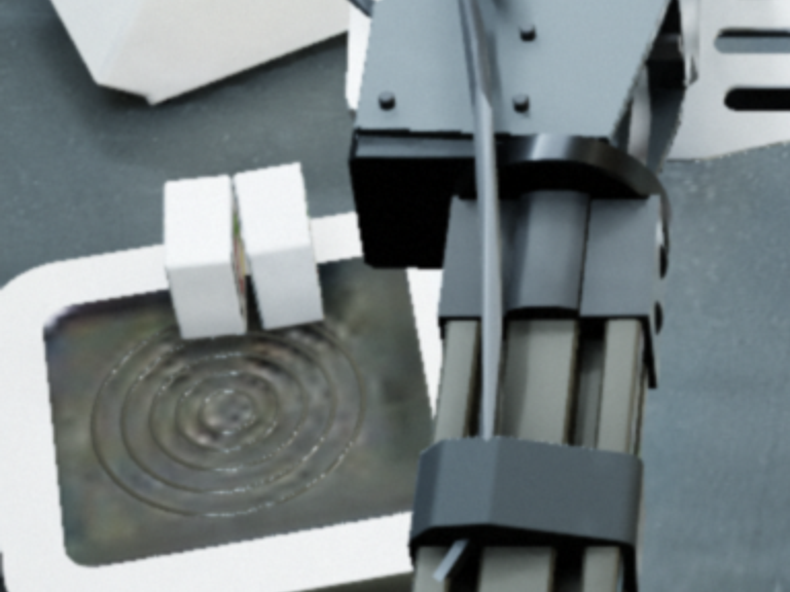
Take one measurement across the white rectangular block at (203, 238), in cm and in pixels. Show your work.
Real span ≈ 5.0 cm
Edges: (202, 179), (207, 336)
Apparent span = sqrt((207 - 202)^2 + (336 - 179)^2) = 157 px
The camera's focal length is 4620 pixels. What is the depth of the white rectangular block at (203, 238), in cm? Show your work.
Distance from the camera = focal length * real span / apparent span = 4620 * 5.0 / 157 = 147.1 cm
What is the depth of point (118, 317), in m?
1.48
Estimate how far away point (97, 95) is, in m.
1.60
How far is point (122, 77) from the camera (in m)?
1.57
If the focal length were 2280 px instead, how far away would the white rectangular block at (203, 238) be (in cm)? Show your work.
Distance from the camera = focal length * real span / apparent span = 2280 * 5.0 / 157 = 72.6 cm
